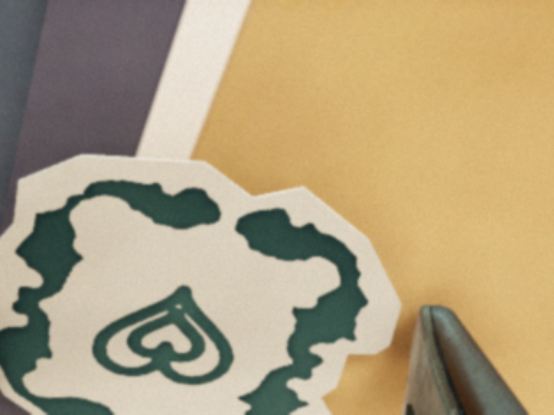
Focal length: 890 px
how far away is the spot at pixel (163, 304) from the camera in this shot
Answer: 4.4 inches
What's the depth of the spot at pixel (499, 320) in this frame?
Answer: 4.7 inches
For this image, determine the depth of the spot at pixel (498, 130).
Answer: 3.8 inches
